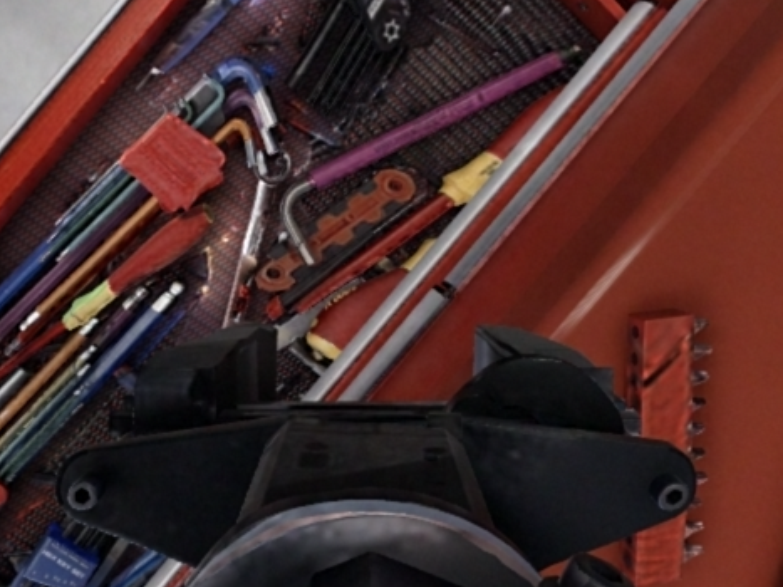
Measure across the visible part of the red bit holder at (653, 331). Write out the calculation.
Physical span ≈ 1.9 cm
Edges: (627, 384), (695, 384)
Span in the image = 695 − 627 = 68 px
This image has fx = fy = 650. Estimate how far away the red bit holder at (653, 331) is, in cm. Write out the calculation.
Depth = focal length × physical span / span in the image = 650 × 1.9 / 68 = 18.2 cm
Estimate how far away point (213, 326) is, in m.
0.379
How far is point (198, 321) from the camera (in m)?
0.377
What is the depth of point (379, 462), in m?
0.086
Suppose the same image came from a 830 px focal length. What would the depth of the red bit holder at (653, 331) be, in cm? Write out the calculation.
Depth = focal length × physical span / span in the image = 830 × 1.9 / 68 = 23.2 cm
